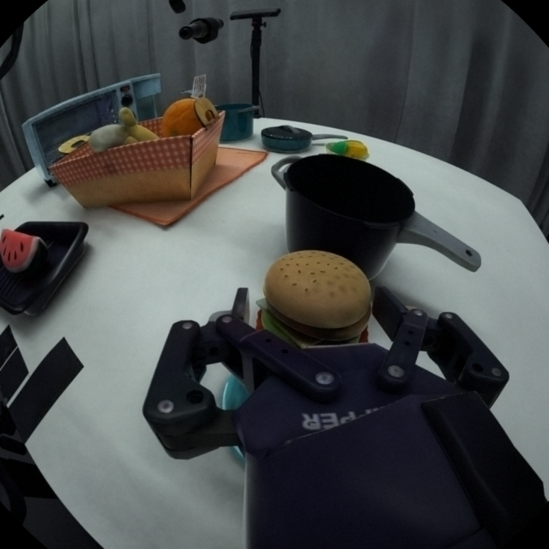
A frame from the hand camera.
Need to know the nearer one: the orange cloth seen at (242, 162) or the black pot seen at (336, 223).
Answer: The black pot
How much distance separates the camera from the watermelon slice seen at (23, 261)?
Answer: Around 0.190 m
Of the spot at (187, 445) and the frying pan seen at (281, 144), which lies nearer to the camera?
Answer: The spot at (187, 445)
